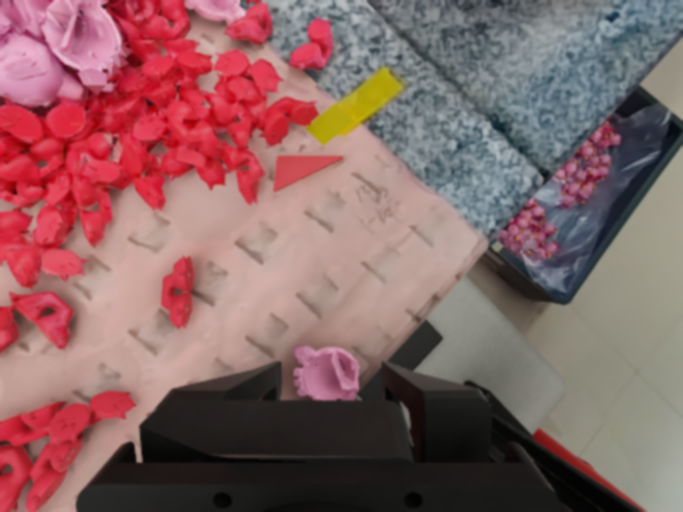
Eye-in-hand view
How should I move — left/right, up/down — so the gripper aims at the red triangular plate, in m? Left 0.024 metres / up 0.100 metres.
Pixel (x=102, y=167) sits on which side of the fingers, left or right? Left.
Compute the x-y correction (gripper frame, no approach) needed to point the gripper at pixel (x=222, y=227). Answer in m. Left 0.057 metres / up 0.072 metres.
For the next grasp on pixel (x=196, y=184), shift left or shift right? Left.
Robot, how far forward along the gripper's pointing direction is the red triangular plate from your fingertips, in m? About 0.029 metres.
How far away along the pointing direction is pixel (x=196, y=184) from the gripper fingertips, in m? About 0.025 metres.
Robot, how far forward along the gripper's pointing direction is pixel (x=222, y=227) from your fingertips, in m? About 0.019 metres.
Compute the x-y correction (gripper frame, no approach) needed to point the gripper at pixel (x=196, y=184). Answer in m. Left 0.071 metres / up 0.094 metres.
